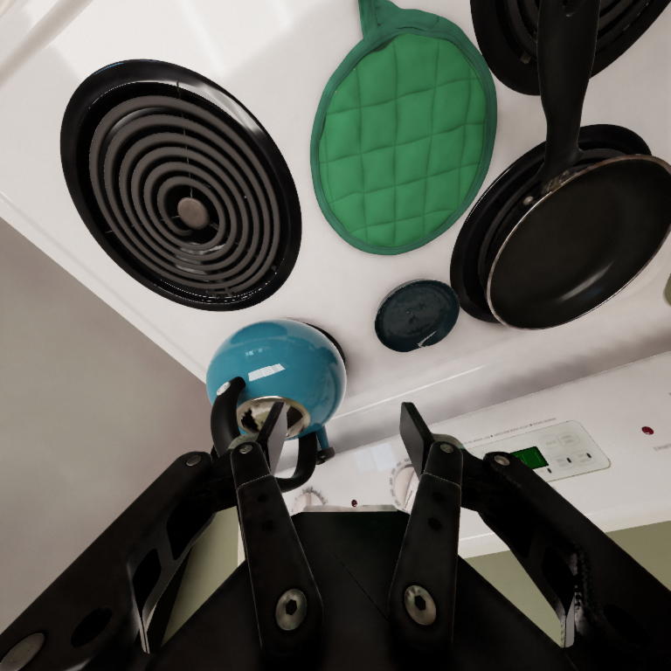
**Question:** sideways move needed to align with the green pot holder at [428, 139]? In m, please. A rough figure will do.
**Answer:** 0.09 m right

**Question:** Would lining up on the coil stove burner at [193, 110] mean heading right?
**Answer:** no

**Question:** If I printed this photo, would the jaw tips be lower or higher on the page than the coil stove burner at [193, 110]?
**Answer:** lower

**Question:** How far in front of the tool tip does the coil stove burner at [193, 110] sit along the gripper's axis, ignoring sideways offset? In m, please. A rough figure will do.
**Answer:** approx. 0.12 m

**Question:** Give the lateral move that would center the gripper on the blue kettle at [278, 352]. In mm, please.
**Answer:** 72 mm left

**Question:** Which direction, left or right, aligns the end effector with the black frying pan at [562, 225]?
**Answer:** right

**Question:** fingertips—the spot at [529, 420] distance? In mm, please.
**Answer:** approx. 299 mm

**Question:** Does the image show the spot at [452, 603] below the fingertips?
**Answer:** yes

